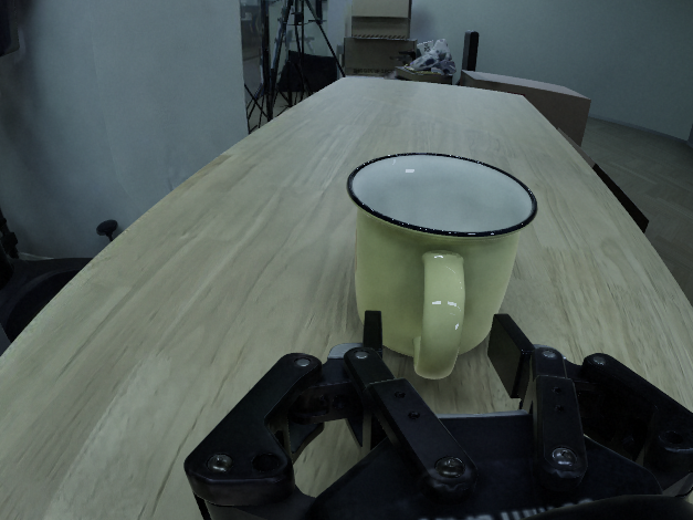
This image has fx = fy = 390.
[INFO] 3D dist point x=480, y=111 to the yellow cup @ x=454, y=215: 0.583 metres
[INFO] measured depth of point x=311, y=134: 0.544 metres
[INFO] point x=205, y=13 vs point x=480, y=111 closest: point x=480, y=111
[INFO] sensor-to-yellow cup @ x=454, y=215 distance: 0.235 metres
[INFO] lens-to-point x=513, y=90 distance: 1.508 metres
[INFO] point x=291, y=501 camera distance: 0.072 metres
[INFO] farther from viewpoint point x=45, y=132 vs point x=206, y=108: point x=206, y=108
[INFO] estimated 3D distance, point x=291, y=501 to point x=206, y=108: 1.760 metres
